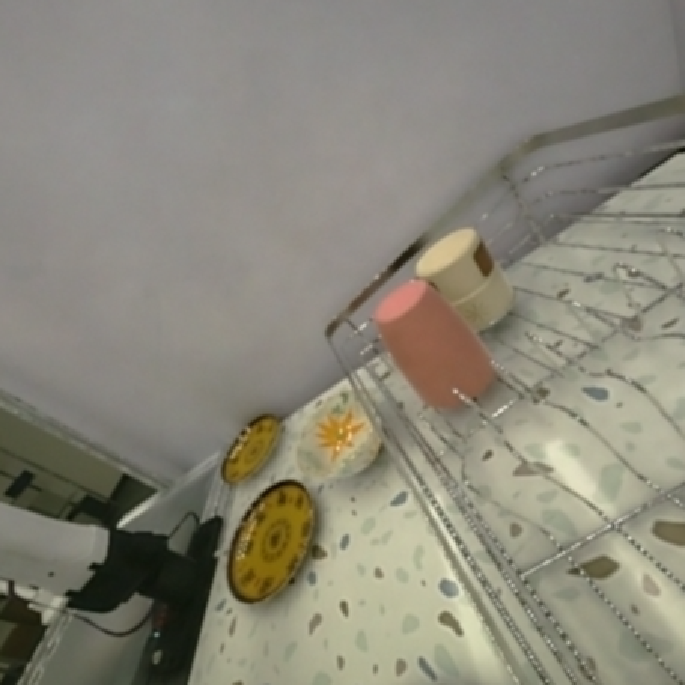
1. Pixel (420, 319) is how far from the camera (centimeters)?
27.4
2. Determine whether the pink cup @ (449, 344) or the amber patterned plate @ (270, 544) is closer to the camera.
pink cup
3. Hey, which is nearer the camera, pixel (82, 595) or pixel (637, 86)?
pixel (82, 595)
